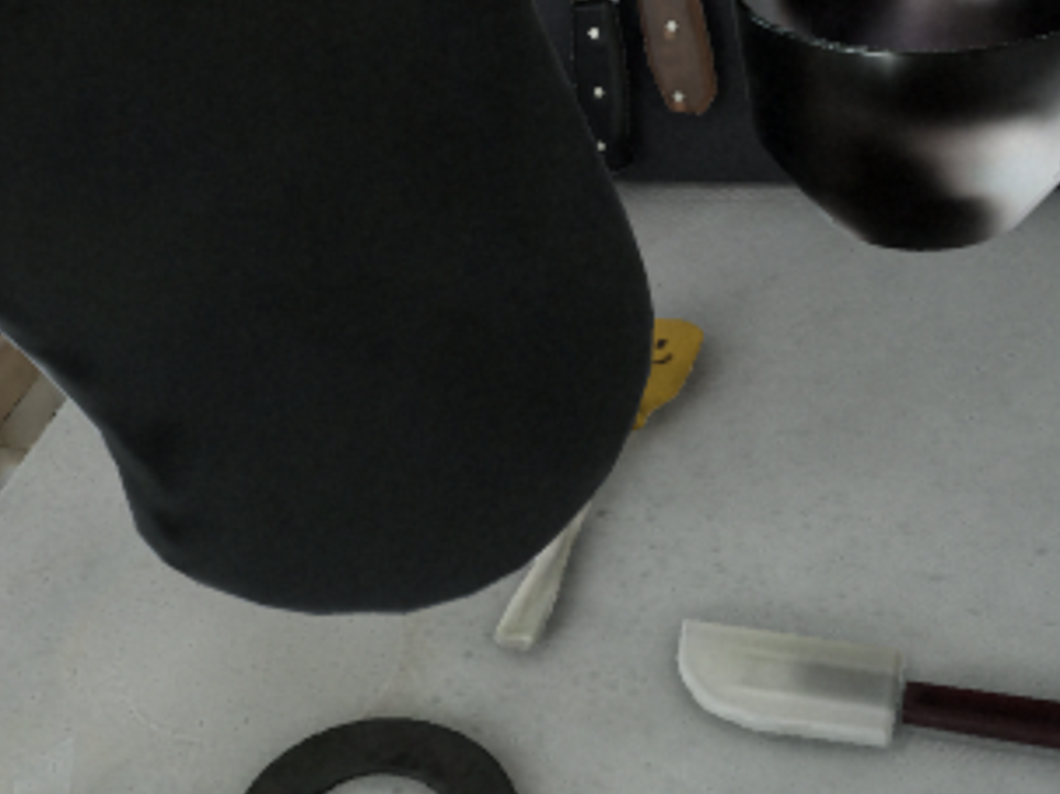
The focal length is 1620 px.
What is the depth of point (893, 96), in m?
0.180
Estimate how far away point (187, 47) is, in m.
0.219
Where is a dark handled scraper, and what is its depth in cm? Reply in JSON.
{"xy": [736, 669], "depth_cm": 65.4}
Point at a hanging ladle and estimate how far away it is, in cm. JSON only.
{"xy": [918, 96], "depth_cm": 17.8}
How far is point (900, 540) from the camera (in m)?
0.715
